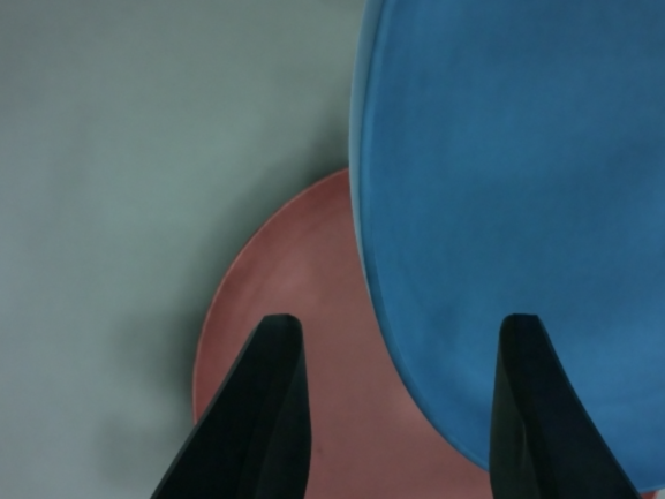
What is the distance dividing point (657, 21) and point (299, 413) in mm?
114

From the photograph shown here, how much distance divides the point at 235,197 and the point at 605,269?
0.791 feet

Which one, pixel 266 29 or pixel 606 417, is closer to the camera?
pixel 606 417

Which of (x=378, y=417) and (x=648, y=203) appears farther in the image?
(x=378, y=417)

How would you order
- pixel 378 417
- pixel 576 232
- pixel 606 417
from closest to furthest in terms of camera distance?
1. pixel 576 232
2. pixel 606 417
3. pixel 378 417

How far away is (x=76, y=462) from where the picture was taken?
0.430 metres

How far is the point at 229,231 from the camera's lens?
0.434 meters

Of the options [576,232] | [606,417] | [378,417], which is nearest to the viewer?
[576,232]

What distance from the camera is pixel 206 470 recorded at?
0.105 metres

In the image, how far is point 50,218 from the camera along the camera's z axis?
0.435m

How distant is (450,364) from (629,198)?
0.056m

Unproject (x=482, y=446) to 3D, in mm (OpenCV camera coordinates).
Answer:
(29, 39, 193)

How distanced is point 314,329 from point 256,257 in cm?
4.1

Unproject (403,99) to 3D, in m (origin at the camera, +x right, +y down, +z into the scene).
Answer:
(0.012, -0.026, 0.169)

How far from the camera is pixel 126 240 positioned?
0.434 metres

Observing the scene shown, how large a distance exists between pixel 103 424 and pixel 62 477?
0.090 ft

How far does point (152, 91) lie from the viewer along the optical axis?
1.435ft

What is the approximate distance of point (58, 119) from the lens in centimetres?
43.7

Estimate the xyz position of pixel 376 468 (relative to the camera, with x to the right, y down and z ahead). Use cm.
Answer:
(1.9, 9.4, 42.5)

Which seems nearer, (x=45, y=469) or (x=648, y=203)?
(x=648, y=203)

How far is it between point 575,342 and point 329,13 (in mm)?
255

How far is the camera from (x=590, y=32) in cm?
18.4

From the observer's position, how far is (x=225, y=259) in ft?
1.421
